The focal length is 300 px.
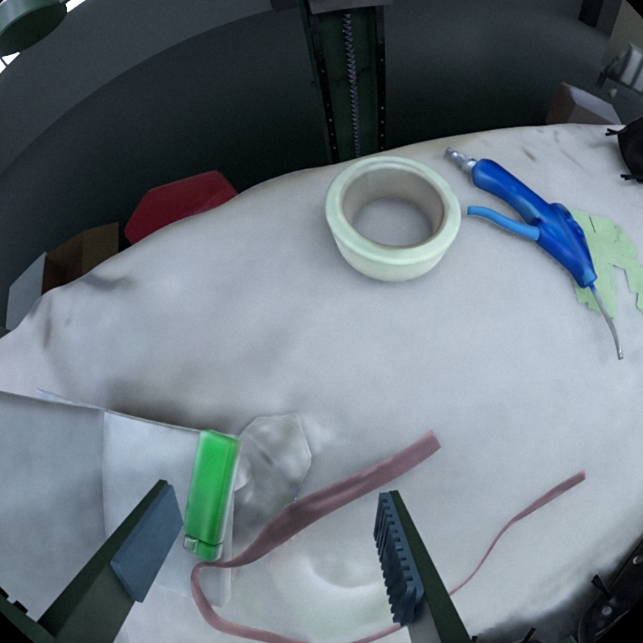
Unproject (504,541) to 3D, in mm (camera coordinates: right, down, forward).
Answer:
(155, 188, 175)

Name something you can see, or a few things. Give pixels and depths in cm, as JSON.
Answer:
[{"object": "blue air blow gun", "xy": [572, 247], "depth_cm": 21.9}, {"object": "pale green tape roll", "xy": [367, 183], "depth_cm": 24.5}, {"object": "pink ribbon strip", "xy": [367, 482], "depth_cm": 18.9}, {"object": "green lighter", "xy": [199, 506], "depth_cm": 13.2}]

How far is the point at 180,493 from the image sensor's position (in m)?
0.144

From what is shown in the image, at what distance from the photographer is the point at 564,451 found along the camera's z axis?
0.189 metres

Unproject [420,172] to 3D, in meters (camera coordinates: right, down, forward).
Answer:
(0.083, -0.123, 0.220)

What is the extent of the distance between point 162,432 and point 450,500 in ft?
0.706

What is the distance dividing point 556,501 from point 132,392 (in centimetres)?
41.6

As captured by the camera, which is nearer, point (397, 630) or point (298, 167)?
point (397, 630)

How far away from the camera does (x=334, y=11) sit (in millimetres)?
321

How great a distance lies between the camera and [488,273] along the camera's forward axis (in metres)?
0.248

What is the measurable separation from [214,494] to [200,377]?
0.456ft

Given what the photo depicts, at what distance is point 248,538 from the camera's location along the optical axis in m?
0.202

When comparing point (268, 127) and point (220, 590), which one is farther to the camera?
point (268, 127)

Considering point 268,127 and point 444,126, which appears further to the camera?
point 268,127

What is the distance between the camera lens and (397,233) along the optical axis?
0.272 m

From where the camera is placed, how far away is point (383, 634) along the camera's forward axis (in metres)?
0.158

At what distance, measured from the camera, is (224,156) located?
4.557 ft

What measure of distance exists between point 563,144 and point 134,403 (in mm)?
644
